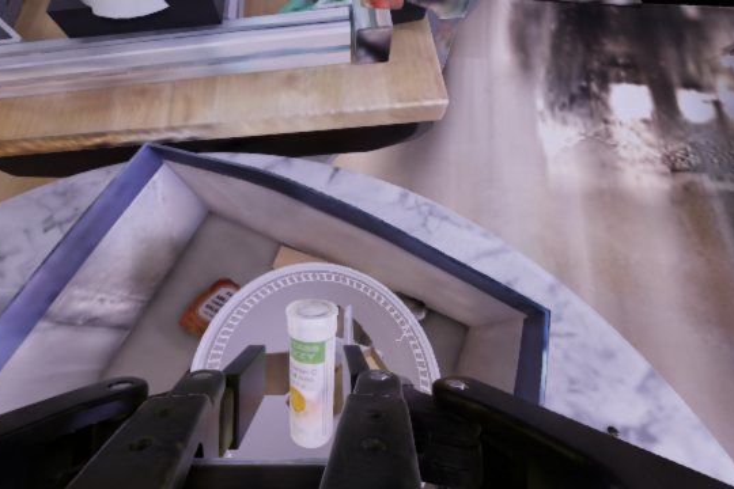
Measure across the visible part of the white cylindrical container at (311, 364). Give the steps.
Actual size ≈ 2.7 cm
Opposite edges: (289, 391), (332, 391)
Apparent size = 332 − 289 = 43 px
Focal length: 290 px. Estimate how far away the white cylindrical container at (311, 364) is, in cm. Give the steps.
Distance from the camera = focal length × actual size ÷ apparent size = 290 × 2.7 ÷ 43 = 18.2 cm
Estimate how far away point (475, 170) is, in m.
1.178
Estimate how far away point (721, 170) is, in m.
1.110
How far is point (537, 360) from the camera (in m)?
0.167
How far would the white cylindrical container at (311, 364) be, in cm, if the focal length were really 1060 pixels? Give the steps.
Distance from the camera = focal length × actual size ÷ apparent size = 1060 × 2.7 ÷ 43 = 66.6 cm
